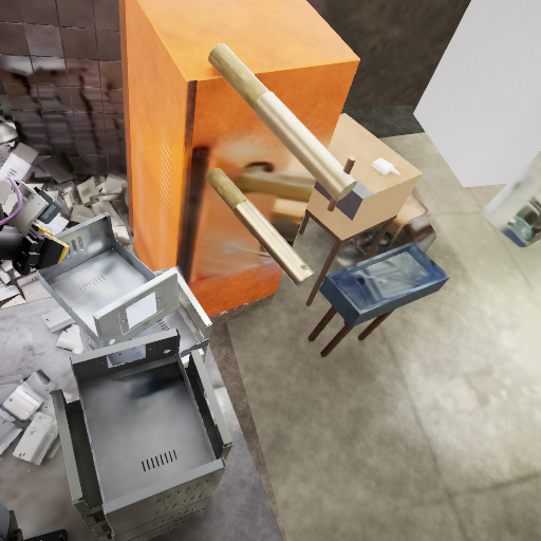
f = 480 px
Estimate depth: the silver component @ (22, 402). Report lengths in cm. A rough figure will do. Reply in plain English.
99cm or so.
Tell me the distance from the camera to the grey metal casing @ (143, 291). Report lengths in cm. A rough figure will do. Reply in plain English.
I'd estimate 78cm.
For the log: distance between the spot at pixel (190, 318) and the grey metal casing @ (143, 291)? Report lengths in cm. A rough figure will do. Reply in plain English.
Estimated: 28cm.
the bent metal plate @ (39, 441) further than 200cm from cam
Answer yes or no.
no
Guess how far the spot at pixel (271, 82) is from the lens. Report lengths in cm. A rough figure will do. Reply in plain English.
117cm from the camera.
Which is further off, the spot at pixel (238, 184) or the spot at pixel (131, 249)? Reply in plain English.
My answer is the spot at pixel (131, 249).
